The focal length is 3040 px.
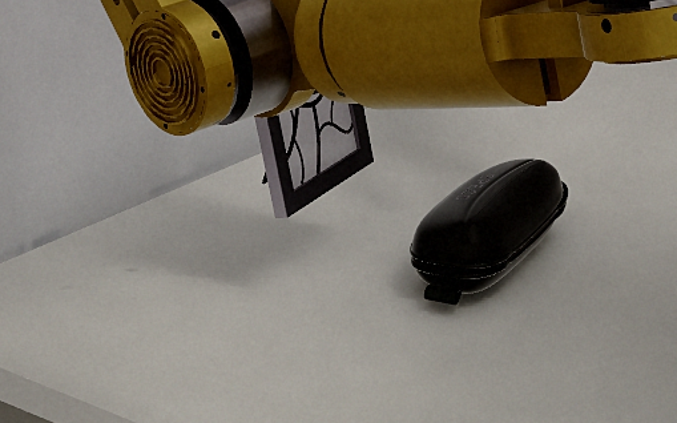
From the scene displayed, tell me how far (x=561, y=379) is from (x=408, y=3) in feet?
1.50

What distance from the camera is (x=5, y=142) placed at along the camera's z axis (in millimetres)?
2096

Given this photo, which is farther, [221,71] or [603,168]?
[603,168]

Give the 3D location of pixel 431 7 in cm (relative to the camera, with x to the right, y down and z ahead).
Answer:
(4.7, -10.3, 153.2)

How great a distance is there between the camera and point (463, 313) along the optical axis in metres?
2.03

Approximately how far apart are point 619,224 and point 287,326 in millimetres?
287

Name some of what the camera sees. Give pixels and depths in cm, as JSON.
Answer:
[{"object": "black glasses case", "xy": [510, 198], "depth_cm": 207.8}]

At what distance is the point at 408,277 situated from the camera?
2.09 metres

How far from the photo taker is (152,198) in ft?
7.30

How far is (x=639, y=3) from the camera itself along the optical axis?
4.673 feet

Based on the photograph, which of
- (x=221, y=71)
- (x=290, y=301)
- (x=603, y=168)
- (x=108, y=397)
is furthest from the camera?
(x=603, y=168)

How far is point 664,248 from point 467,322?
18.6cm

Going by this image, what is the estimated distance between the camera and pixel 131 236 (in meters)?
2.16

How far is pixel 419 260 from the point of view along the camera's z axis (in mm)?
2044

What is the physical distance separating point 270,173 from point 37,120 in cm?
18.6

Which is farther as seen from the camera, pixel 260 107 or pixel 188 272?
pixel 188 272

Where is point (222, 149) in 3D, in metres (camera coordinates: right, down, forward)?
(-0.087, -0.046, 2.272)

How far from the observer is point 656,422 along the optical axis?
188.1 centimetres
